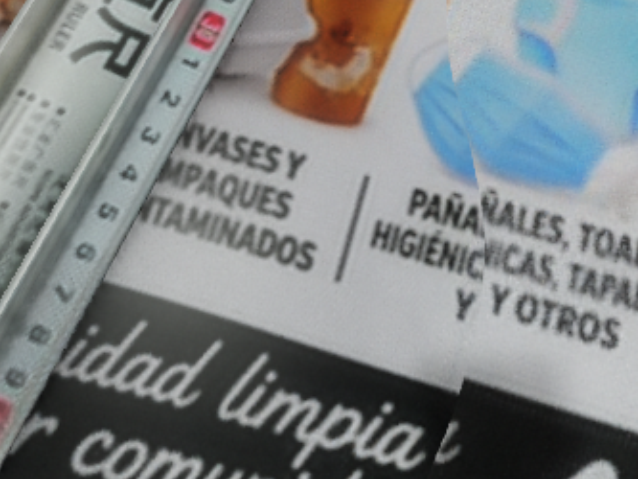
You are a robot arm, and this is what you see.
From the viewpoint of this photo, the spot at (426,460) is 6 inches away.
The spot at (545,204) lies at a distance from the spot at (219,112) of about 3 inches.
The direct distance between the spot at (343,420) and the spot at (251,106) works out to 3 inches.
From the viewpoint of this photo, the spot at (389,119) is 7 inches away.
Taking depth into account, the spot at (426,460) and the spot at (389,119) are 3 inches apart.
